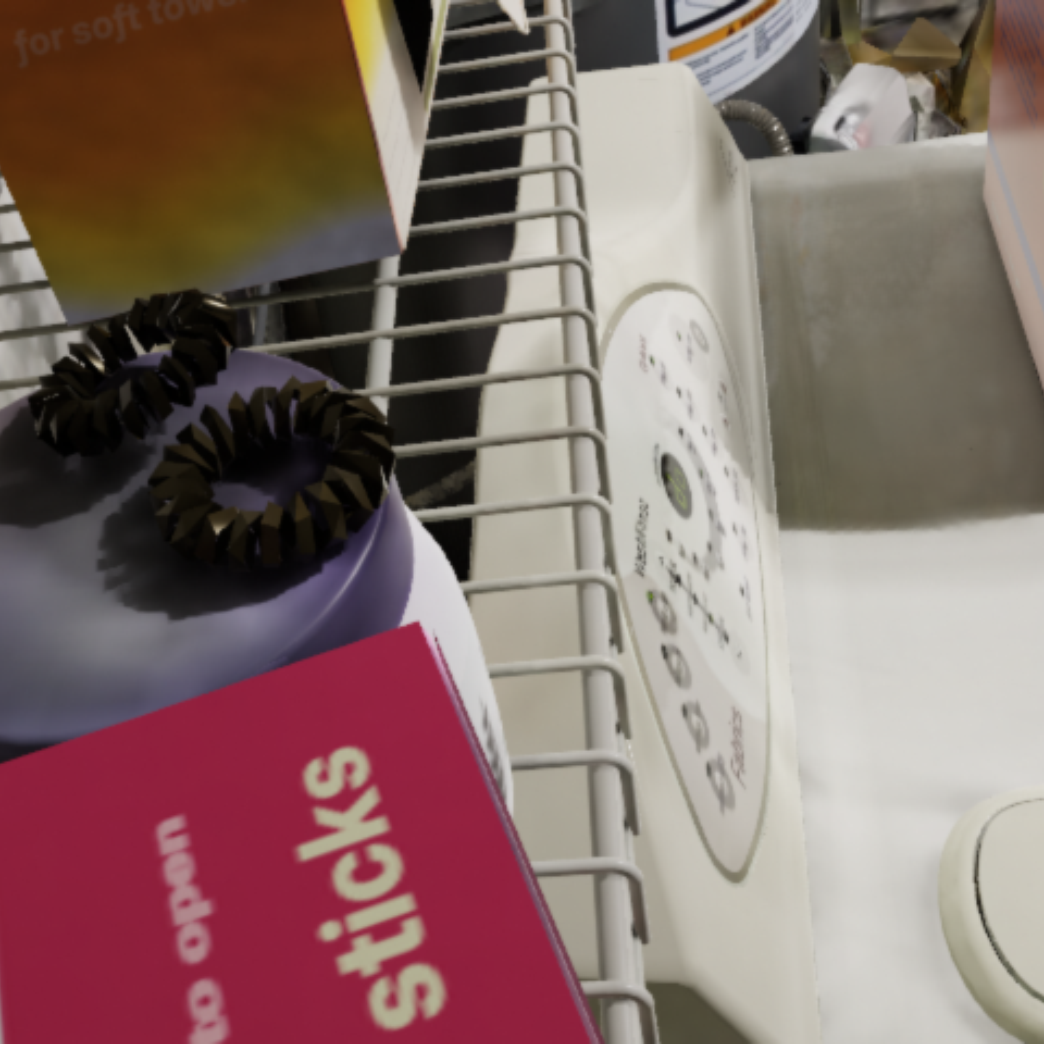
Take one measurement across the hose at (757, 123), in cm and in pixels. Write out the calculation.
Physical size: about 5.9 cm
Opposite edges: (724, 101), (791, 146)
Apparent size = sqrt((791 - 724)^2 + (146 - 101)^2) = 81 px
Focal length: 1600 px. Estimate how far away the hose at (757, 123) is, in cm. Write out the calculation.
Depth = focal length * physical size / apparent size = 1600 * 5.9 / 81 = 116.5 cm
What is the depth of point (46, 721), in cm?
22.2
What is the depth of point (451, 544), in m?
1.52
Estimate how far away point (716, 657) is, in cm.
64.1
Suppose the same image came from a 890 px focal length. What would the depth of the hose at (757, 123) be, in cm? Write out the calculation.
Depth = focal length * physical size / apparent size = 890 * 5.9 / 81 = 64.8 cm
